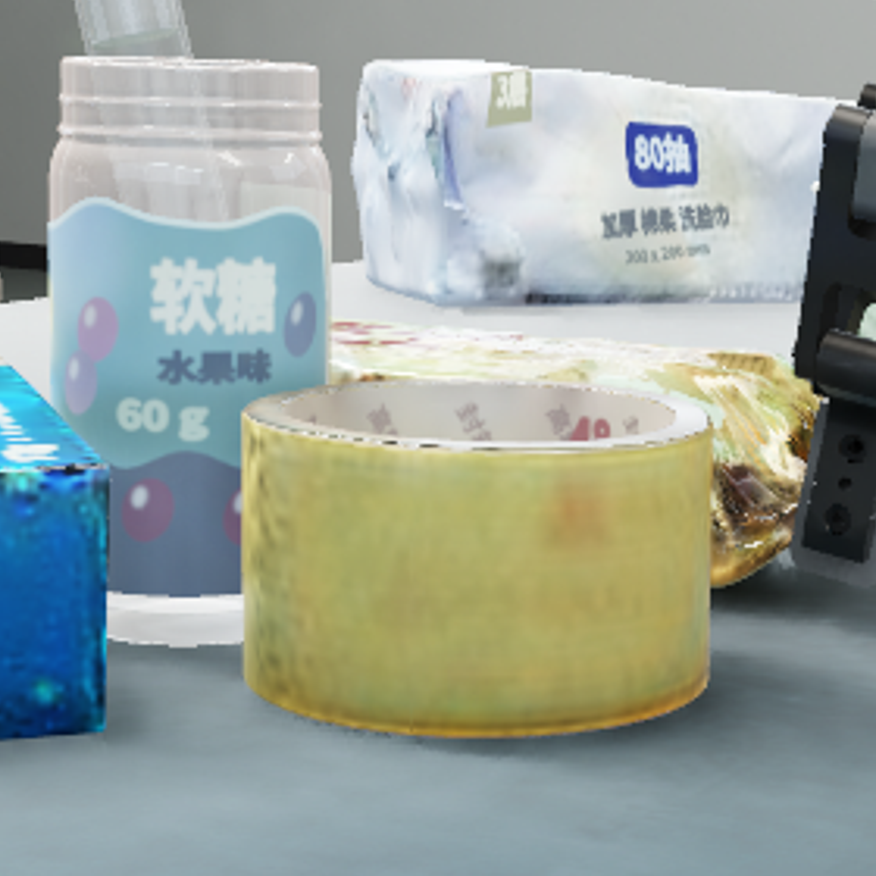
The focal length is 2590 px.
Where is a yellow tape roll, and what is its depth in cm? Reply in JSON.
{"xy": [411, 545], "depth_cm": 45.9}
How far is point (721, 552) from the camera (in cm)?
57.5
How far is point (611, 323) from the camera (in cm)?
109.1
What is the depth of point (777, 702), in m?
0.500
